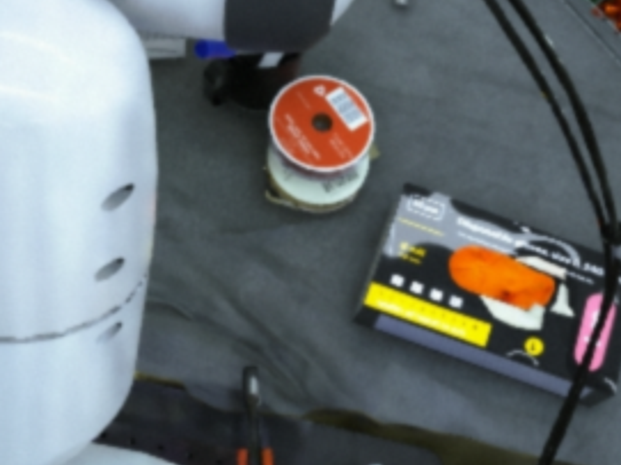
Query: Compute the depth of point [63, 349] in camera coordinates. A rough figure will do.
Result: That's 41 centimeters.
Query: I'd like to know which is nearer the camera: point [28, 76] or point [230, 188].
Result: Closer: point [28, 76]
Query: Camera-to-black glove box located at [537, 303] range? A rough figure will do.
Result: I'd estimate 100 centimeters.
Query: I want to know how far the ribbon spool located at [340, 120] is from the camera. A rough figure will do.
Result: Looks like 103 centimeters.
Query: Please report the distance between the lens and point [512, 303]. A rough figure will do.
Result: Roughly 100 centimeters.
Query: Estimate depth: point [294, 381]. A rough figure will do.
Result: 101 centimeters.
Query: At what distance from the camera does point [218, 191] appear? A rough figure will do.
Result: That's 107 centimeters.
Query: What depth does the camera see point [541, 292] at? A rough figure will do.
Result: 101 centimeters, roughly.
